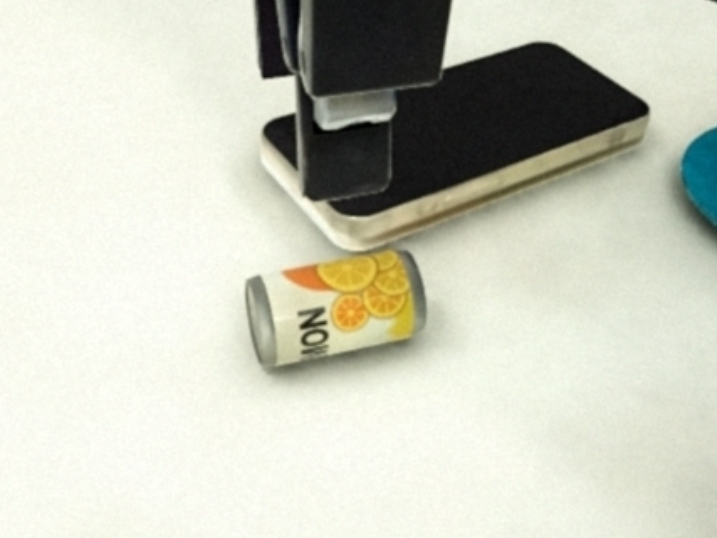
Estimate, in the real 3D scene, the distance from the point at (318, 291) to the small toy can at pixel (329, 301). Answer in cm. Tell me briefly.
roughly 0.5 cm
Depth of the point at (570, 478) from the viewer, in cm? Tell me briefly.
I'd say 28.5 cm.
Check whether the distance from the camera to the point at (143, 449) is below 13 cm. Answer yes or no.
no
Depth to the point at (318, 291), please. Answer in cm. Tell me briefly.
It's roughly 29.9 cm from the lens.
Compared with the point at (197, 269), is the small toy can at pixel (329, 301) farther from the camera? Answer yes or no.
no
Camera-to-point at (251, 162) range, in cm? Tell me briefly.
39.4 cm from the camera.
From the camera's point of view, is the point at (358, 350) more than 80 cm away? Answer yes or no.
no
